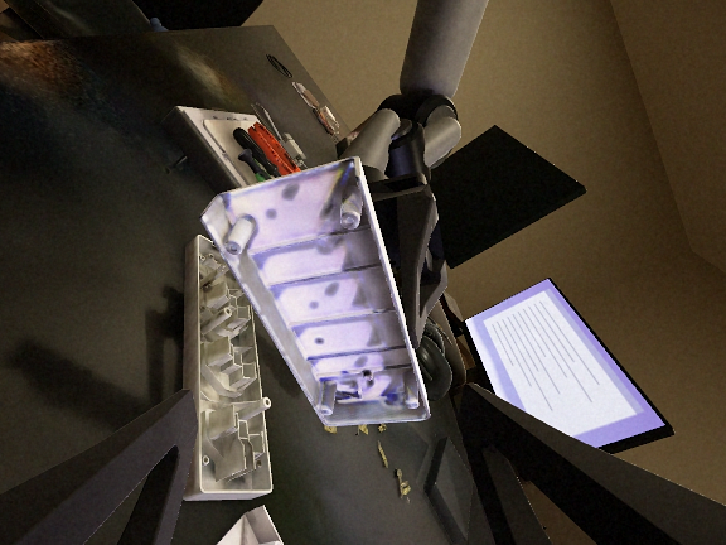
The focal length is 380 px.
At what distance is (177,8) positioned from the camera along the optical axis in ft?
4.137

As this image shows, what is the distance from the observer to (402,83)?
35.3 centimetres

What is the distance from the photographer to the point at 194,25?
1.294m

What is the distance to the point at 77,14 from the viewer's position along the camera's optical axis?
0.875m

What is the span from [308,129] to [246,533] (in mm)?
950

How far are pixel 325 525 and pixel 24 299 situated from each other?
0.879ft

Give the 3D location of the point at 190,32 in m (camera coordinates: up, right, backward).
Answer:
(0.421, -0.304, -0.642)

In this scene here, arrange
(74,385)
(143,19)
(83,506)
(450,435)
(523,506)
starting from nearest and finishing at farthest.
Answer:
(83,506)
(523,506)
(74,385)
(450,435)
(143,19)

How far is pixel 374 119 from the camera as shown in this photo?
300 mm

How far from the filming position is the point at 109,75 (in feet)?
1.208

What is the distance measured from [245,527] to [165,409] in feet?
0.662

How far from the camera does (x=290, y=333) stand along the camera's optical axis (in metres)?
0.188

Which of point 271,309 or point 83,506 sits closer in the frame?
point 83,506

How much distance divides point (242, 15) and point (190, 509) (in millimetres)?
1537

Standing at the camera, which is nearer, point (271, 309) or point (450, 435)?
point (271, 309)

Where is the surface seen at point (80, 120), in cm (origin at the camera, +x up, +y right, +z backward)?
(12.8, -24.0, -29.9)

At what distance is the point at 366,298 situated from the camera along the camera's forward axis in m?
0.175
